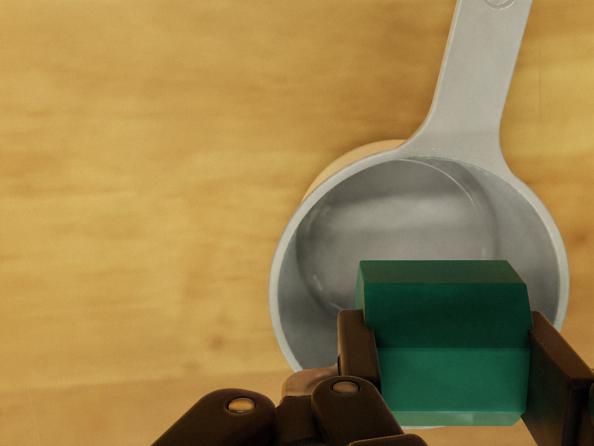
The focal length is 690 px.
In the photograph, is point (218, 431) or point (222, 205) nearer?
point (218, 431)

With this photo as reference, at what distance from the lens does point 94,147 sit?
0.248 meters

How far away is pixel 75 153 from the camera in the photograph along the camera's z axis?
0.817 feet

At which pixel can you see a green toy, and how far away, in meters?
[443,357], 0.151 meters

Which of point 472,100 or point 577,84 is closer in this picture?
point 472,100

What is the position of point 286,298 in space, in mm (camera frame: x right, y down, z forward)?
(-3, 24, 216)

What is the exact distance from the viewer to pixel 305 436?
4.62 inches

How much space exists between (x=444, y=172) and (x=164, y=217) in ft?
0.340

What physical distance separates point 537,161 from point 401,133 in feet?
0.165

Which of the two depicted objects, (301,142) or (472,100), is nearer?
(472,100)

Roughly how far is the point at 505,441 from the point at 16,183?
0.703ft

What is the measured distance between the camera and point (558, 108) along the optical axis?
24.2 centimetres

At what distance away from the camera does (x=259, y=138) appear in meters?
0.247

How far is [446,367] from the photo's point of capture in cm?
15.2

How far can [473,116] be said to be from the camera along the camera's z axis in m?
0.185

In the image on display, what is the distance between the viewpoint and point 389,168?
24.7cm

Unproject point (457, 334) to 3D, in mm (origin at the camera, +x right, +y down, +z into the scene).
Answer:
(36, 25, 152)

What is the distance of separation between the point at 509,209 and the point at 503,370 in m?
0.083
